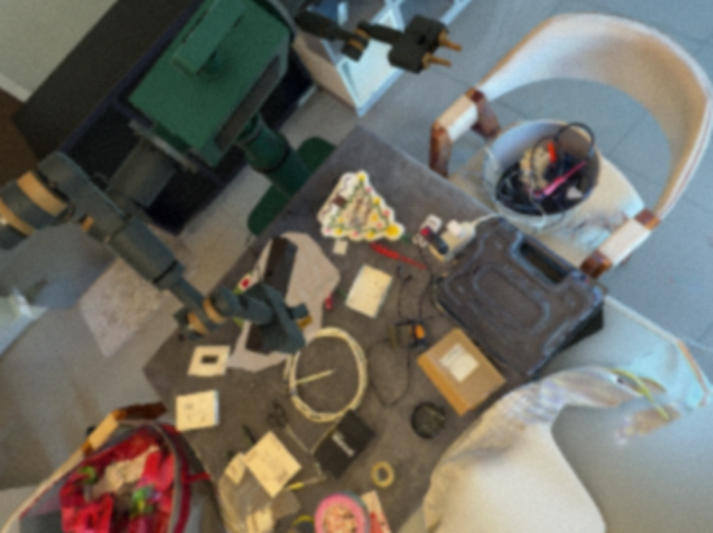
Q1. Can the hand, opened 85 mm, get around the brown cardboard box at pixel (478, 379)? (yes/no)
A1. no

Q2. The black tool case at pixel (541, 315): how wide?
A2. 265 mm or so.

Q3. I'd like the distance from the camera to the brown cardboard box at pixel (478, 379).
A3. Depth: 932 mm.

